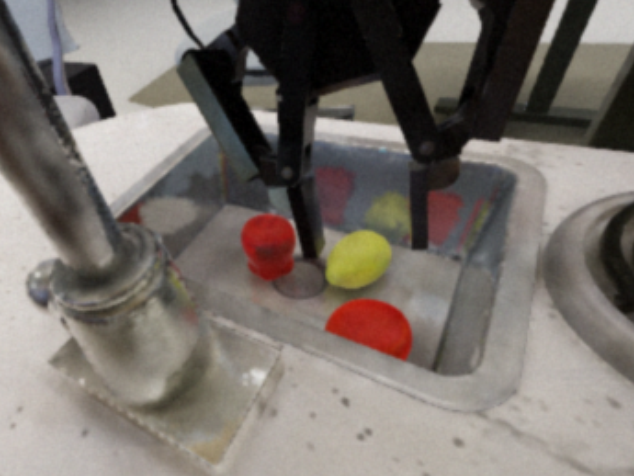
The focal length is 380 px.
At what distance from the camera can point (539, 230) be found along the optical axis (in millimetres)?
226

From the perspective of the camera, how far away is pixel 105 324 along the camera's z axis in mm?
95

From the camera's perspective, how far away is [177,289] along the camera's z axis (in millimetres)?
114

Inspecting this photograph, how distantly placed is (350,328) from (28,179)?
172 millimetres

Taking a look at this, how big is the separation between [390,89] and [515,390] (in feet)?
0.401

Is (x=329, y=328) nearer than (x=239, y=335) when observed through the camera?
No

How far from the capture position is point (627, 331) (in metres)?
0.167

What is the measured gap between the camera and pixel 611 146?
1.484 ft

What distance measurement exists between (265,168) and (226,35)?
5.6 cm

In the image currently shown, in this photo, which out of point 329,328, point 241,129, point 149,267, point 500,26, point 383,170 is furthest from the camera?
point 383,170

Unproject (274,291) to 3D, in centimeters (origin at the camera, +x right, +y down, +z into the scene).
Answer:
(-3.6, 4.2, 27.6)

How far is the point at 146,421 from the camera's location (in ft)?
0.398

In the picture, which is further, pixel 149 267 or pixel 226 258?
pixel 226 258

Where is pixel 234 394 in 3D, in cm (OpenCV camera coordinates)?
(-3.2, 5.9, 13.2)

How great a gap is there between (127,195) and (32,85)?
204 millimetres

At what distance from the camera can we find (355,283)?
262 millimetres

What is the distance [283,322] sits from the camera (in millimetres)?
175
